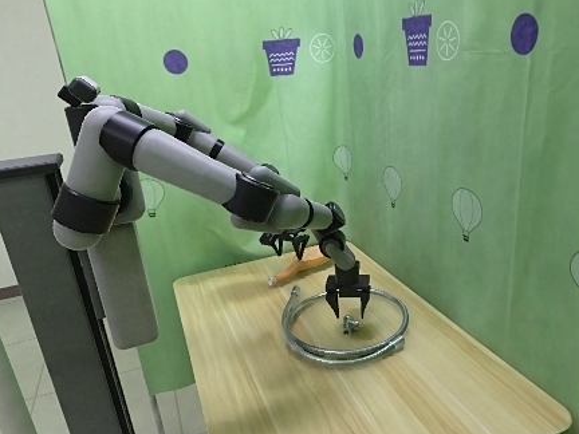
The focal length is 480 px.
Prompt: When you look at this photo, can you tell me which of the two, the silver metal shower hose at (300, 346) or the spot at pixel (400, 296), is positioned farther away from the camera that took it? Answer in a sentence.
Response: I'd go with the spot at pixel (400, 296).

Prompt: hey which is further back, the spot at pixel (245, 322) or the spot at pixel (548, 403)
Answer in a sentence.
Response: The spot at pixel (245, 322) is more distant.

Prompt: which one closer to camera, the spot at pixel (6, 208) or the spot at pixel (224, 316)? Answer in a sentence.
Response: That would be the spot at pixel (6, 208).

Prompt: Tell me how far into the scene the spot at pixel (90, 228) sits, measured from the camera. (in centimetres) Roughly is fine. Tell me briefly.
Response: Close to 85 centimetres.

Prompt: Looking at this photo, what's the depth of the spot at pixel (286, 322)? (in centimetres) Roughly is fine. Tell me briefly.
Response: 118 centimetres.

